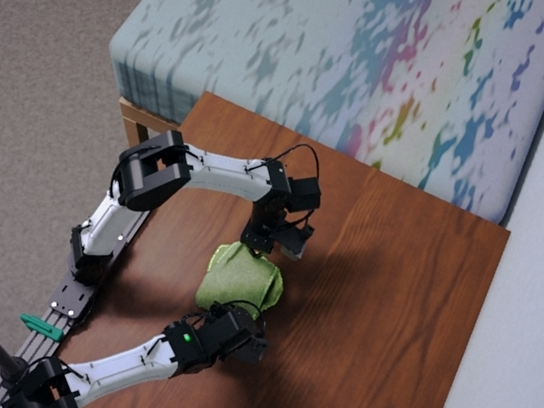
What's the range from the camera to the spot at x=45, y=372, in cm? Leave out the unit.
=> 110
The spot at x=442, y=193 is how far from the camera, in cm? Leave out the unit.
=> 173
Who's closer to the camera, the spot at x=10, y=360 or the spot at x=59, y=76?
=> spot at x=10, y=360
